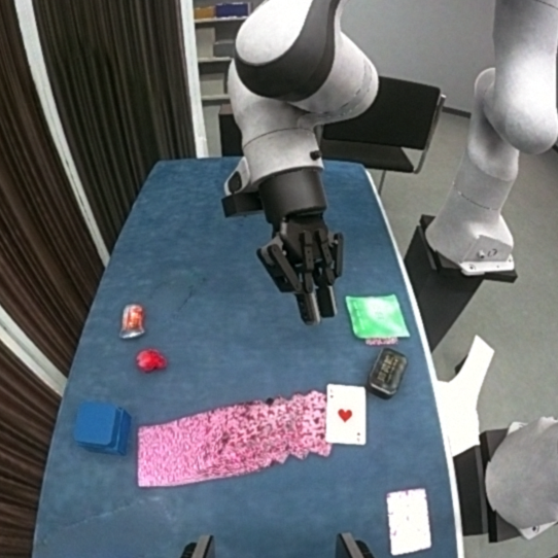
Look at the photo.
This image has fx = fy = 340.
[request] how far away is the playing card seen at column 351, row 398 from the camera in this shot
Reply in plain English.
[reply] The camera is 18.0 inches from the playing card seen at column 351, row 398.
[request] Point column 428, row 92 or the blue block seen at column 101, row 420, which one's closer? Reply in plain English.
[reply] the blue block seen at column 101, row 420
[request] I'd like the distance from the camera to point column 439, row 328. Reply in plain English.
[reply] Looks like 31.8 inches.
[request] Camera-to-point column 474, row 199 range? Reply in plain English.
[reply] It's about 21.5 inches away.
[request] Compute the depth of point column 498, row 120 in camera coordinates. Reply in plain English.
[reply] Roughly 15.8 inches from the viewpoint.
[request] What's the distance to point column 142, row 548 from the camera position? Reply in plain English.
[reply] Its depth is about 11.9 inches.
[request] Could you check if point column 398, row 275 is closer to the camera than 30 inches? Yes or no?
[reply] yes
